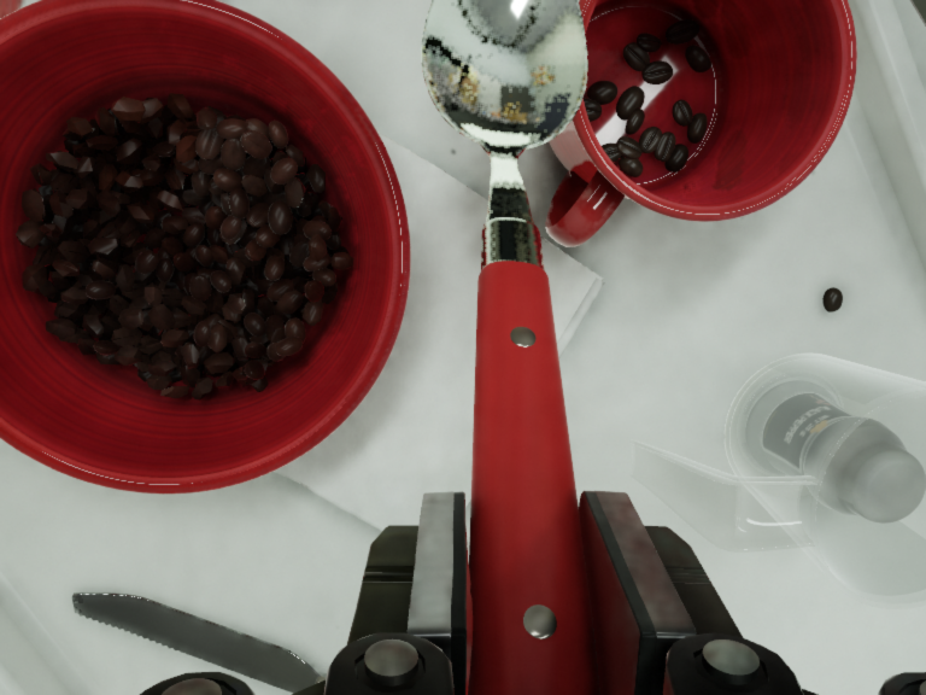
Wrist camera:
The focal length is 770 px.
**Question:** From the tips of the fingers, how far is it to the red mug at pixel x=785, y=80?
A. 8.7 in
B. 31.5 in
C. 20.5 in
D. 13.3 in
**Answer:** A

**Question:** From the tips of the fingers, how far is it to the knife at pixel x=182, y=638?
A. 4.9 in
B. 10.8 in
**Answer:** B

